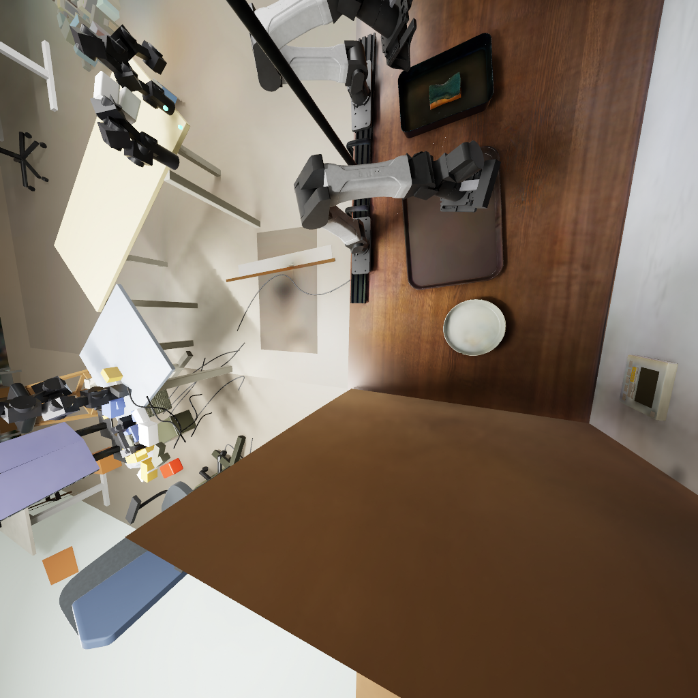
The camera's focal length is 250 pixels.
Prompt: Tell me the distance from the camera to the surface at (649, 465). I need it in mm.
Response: about 526 millimetres

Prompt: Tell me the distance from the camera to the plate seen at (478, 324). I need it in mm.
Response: about 827 millimetres

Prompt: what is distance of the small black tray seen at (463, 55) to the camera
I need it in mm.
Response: about 757 millimetres

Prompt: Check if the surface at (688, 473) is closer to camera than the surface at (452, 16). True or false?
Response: true

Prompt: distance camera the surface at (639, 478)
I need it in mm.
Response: about 477 millimetres

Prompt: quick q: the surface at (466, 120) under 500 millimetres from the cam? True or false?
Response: false

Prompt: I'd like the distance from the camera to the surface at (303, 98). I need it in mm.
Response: about 558 millimetres

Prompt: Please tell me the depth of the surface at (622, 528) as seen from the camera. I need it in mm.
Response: about 353 millimetres

